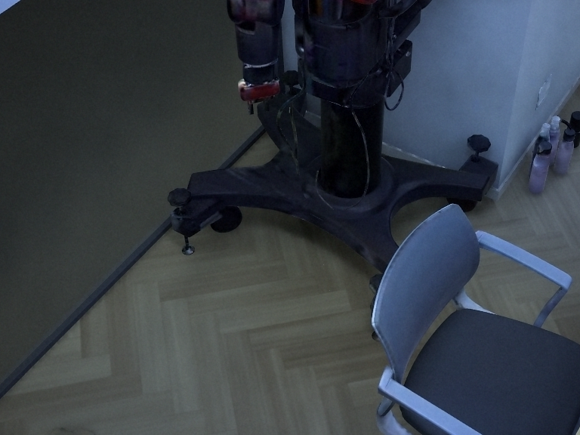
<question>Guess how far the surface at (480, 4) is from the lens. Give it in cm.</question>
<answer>292 cm</answer>
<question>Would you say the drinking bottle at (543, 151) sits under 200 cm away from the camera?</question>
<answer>no</answer>
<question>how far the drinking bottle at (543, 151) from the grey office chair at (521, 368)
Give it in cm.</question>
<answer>114 cm</answer>
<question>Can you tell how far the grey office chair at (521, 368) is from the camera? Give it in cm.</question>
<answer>241 cm</answer>
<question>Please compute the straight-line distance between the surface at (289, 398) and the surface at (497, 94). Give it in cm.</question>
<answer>124 cm</answer>
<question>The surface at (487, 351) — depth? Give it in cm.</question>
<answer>245 cm</answer>
